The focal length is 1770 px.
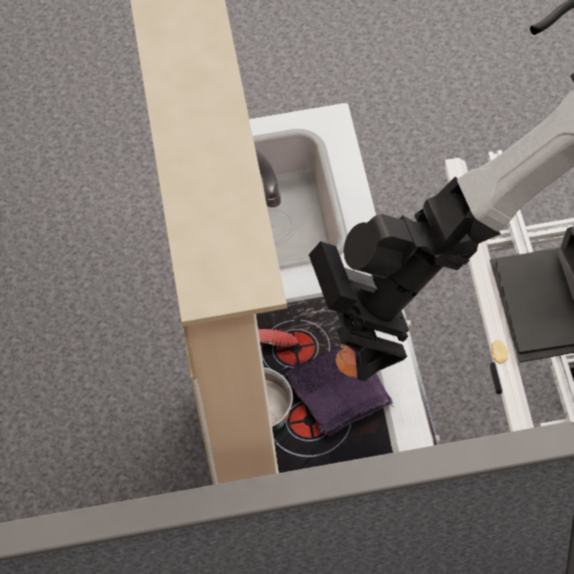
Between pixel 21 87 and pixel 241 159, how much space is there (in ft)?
5.361

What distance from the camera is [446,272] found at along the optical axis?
3.202 meters

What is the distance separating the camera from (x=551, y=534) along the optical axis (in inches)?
82.65

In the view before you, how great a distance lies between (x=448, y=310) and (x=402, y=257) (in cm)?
108.1

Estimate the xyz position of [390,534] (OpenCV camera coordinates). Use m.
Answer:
(0.119, 0.283, 2.032)

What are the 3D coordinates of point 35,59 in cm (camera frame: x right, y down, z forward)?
(-50.8, -45.9, 357.6)

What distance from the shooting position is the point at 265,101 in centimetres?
346.8

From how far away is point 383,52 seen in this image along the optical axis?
3.523m

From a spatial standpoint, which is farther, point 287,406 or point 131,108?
point 131,108

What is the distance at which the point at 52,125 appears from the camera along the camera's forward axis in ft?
11.386

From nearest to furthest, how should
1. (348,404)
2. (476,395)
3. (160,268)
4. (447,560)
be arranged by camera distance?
(447,560), (348,404), (476,395), (160,268)

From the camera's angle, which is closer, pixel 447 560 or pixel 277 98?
pixel 447 560

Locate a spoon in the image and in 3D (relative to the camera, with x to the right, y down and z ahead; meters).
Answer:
[271,338], at (-0.021, 0.068, 2.348)

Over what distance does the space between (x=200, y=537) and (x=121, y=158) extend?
155.4 cm

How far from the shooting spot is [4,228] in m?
3.328

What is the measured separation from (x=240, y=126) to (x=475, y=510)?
51.3 cm

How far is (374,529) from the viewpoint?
2017mm

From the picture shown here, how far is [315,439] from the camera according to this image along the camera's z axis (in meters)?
2.270
